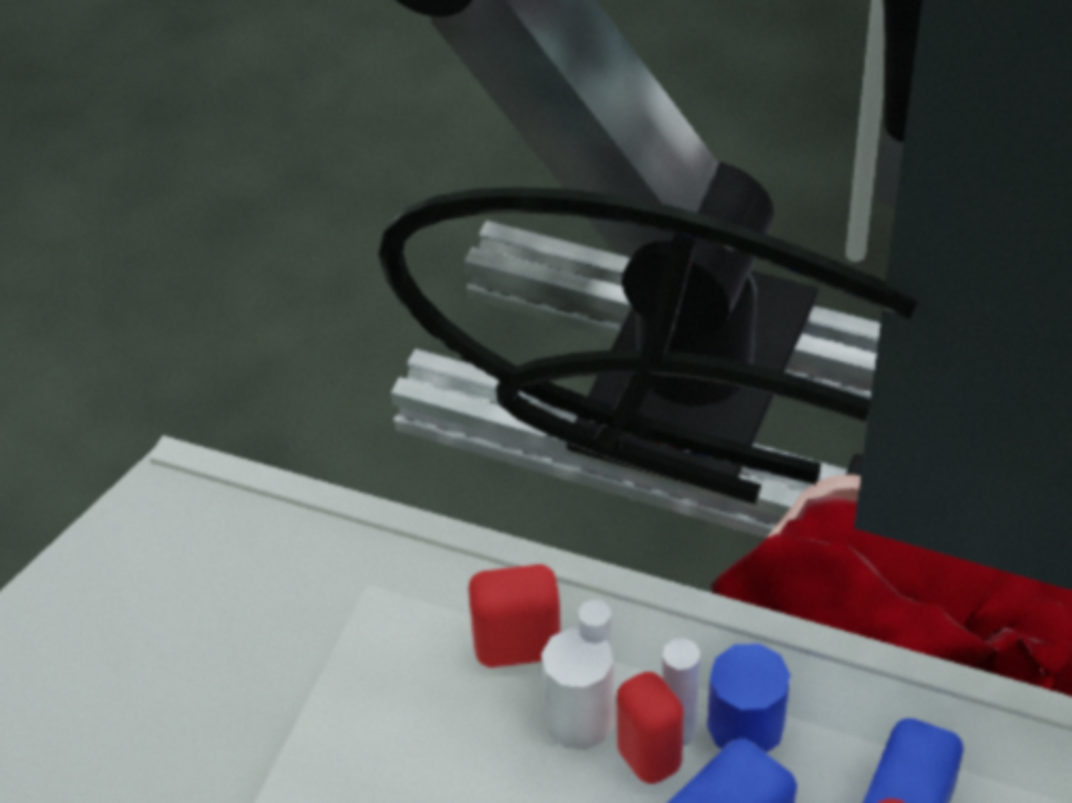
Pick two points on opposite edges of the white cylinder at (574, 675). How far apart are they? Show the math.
True span ≈ 1.5 cm
Opposite edges: (543, 675), (613, 675)
Span in pixels = 613 - 543 = 70 px
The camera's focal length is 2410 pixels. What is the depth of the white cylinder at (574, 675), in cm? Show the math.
Depth = focal length × true span / span in pixels = 2410 × 1.5 / 70 = 51.6 cm
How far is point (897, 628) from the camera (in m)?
0.752
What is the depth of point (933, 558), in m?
0.808
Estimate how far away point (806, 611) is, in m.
0.764
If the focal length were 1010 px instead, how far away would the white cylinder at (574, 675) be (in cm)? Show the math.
Depth = focal length × true span / span in pixels = 1010 × 1.5 / 70 = 21.6 cm
